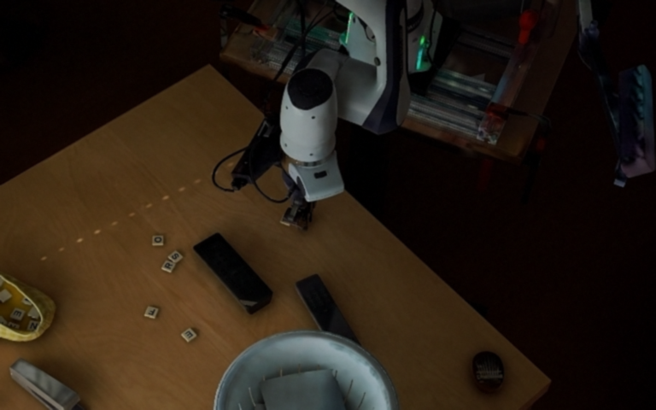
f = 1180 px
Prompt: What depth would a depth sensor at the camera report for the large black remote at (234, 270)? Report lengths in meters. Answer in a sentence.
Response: The camera is separated from the large black remote at (234, 270) by 1.98 m.

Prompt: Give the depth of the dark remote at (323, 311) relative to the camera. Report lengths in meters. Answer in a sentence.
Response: From the viewpoint of this photo, the dark remote at (323, 311) is 1.94 m away.

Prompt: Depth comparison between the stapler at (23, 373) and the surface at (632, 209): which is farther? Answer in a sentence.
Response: Comparing the surface at (632, 209) and the stapler at (23, 373), the more distant object is the surface at (632, 209).

